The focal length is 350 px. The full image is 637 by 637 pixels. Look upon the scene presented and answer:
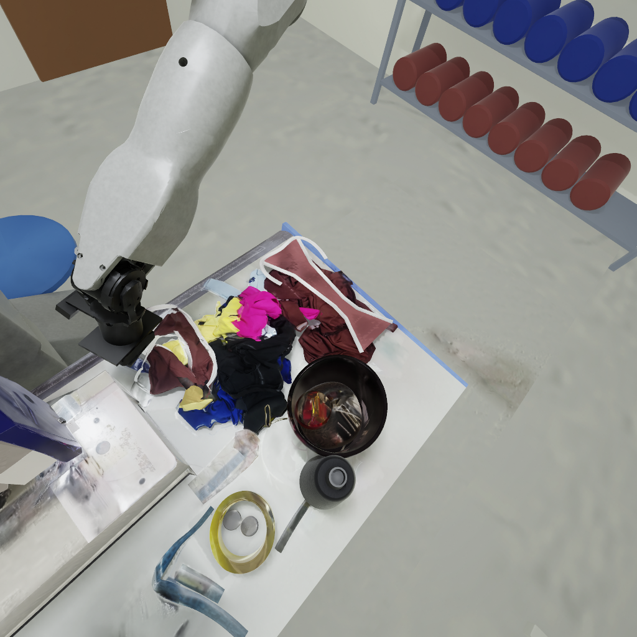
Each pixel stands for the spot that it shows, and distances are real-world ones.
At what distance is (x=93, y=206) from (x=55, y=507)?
374mm

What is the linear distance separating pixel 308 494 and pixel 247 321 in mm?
315

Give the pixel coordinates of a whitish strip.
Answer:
[236, 451]

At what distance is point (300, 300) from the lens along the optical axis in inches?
28.27

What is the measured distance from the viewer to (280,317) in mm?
690

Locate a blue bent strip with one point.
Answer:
(186, 599)

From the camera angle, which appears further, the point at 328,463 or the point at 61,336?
the point at 61,336

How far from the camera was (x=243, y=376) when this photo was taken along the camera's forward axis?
1.927 ft

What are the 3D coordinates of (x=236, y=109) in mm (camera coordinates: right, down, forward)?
(-102, -260, 431)

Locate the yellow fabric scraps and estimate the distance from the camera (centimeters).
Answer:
(225, 323), 63.5 centimeters

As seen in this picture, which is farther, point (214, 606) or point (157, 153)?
point (214, 606)

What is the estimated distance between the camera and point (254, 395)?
1.984 ft

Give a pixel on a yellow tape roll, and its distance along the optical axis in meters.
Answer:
(236, 567), 0.479 meters

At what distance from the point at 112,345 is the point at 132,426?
0.13m

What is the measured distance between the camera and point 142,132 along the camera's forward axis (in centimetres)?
39.8

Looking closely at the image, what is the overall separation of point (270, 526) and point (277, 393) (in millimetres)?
204

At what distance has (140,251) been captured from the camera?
1.363 feet

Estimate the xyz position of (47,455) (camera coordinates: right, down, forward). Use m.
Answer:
(-0.278, 0.140, 0.356)

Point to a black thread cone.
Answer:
(316,483)

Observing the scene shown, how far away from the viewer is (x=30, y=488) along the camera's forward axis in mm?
439

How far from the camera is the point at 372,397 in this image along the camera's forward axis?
1.921 ft

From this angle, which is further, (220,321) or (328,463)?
(220,321)

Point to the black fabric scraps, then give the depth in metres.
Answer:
[245, 356], 0.608 metres
